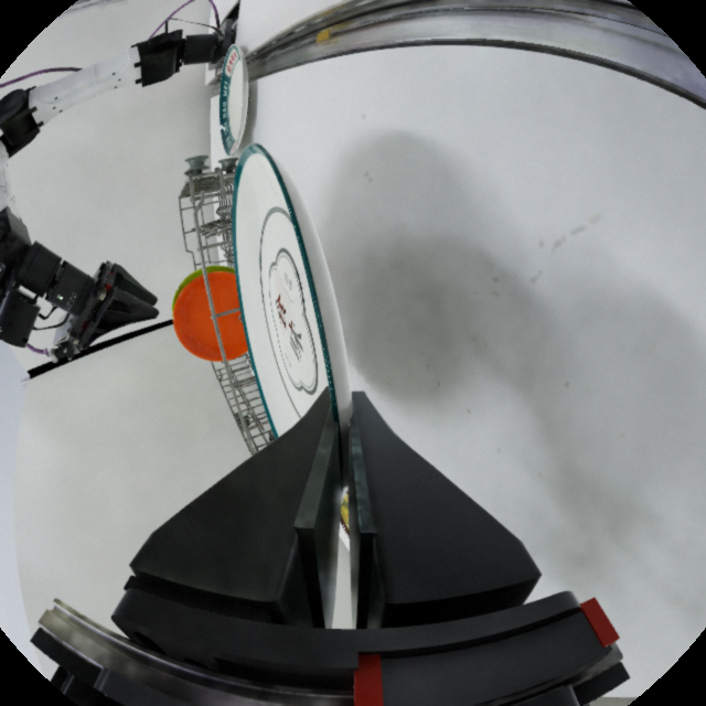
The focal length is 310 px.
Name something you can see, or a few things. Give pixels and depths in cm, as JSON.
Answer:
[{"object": "dish rack", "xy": [230, 164], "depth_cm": 31.7}, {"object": "white plate", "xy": [280, 349], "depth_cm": 18.6}]

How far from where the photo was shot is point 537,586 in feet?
0.43

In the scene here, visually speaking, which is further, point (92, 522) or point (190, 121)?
point (190, 121)

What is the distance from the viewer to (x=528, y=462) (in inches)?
5.06

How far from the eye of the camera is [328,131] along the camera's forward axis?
7.36 inches

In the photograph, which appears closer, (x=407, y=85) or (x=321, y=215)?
(x=407, y=85)

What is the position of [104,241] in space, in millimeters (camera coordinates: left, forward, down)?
(727, 653, -327)

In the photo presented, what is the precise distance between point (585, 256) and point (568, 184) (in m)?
0.03

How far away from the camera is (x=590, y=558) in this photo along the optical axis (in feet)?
0.32

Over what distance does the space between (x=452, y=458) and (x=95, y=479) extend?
2.711ft

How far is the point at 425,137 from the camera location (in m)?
0.12

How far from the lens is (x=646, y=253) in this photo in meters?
0.06

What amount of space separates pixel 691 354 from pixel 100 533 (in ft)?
2.90

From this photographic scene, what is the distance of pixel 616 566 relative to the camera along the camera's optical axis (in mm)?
84

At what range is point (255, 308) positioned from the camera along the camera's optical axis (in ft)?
0.71

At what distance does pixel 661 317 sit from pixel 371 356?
192 millimetres

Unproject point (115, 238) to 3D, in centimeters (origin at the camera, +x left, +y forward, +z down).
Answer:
(69.7, 67.2, -33.5)
